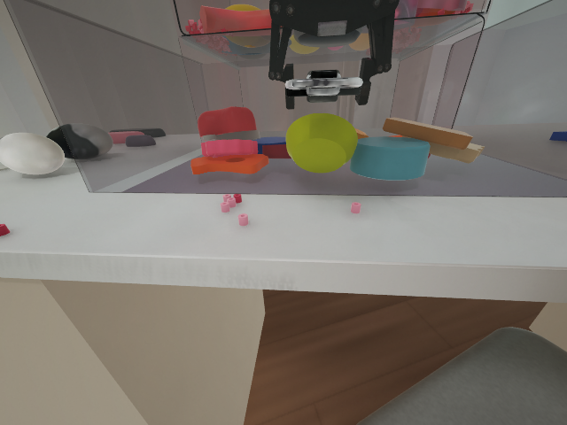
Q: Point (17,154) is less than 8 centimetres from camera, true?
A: no
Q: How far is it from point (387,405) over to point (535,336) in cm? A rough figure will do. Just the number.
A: 34
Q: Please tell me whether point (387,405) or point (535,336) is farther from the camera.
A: point (535,336)
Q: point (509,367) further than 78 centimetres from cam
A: no
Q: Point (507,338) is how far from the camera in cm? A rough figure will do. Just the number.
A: 41
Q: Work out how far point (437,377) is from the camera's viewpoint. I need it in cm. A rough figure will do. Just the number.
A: 36
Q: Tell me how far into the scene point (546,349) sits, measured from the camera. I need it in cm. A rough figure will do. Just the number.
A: 39
